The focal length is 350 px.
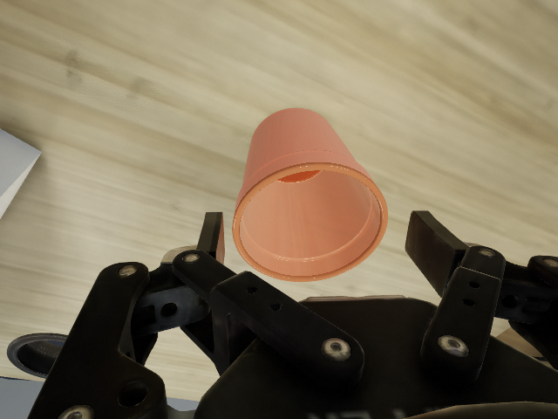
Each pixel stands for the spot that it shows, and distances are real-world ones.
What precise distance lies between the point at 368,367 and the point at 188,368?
0.38 meters

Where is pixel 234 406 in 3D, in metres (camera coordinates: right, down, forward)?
(-0.009, 0.038, 0.067)

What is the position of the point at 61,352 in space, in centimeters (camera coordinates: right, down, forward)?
(-4.7, 3.1, 7.5)

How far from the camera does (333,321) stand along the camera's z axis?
0.09 meters

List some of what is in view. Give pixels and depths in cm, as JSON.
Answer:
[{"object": "orange cup", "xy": [325, 218], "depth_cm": 21.7}]

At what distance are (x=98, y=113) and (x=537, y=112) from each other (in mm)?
281

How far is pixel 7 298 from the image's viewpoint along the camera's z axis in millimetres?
307

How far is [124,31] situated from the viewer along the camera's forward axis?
0.603 ft

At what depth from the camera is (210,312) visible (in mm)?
121

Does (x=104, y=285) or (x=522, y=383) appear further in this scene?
(x=104, y=285)

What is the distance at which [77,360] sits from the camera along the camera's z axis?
73mm

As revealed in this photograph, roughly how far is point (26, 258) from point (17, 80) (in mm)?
151

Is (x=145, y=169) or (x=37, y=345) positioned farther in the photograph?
(x=37, y=345)

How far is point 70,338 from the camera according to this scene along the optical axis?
0.259 ft

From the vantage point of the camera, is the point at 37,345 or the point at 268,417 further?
the point at 37,345

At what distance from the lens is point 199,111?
214 mm

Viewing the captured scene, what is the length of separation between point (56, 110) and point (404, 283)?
31.1 centimetres

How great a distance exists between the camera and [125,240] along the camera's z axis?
275 mm
